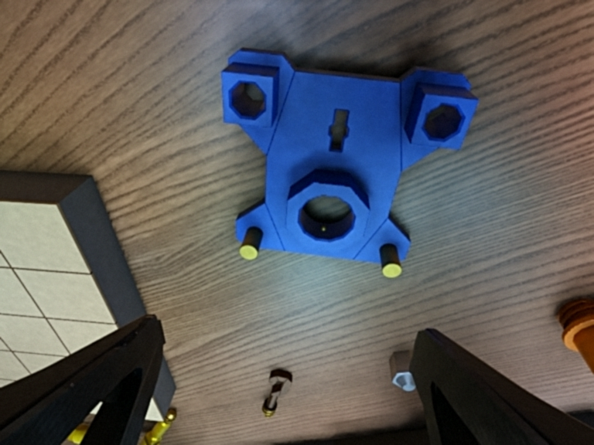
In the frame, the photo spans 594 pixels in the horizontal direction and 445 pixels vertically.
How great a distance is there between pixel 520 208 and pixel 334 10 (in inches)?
5.83

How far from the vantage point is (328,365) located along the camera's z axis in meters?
0.309

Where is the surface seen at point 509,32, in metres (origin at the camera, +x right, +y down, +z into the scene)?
(0.091, -0.081, 0.145)

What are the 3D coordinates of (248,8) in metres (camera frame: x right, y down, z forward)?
(-0.021, -0.094, 0.150)

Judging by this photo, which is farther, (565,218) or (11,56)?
(565,218)

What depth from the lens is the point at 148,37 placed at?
0.161 meters

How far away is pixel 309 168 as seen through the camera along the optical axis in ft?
0.602

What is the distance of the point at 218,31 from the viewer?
15.6cm

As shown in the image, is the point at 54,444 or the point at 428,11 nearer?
the point at 54,444

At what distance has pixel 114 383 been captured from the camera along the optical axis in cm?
7.3

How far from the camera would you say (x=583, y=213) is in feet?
0.632

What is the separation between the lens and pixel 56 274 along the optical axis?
21.7cm

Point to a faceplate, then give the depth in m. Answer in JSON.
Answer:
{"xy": [388, 146], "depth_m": 0.172}

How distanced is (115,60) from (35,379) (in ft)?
0.522

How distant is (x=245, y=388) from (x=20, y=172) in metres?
0.272

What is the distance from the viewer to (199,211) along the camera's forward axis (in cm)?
21.9

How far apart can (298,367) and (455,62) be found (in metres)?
0.272

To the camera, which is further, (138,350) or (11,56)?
(11,56)
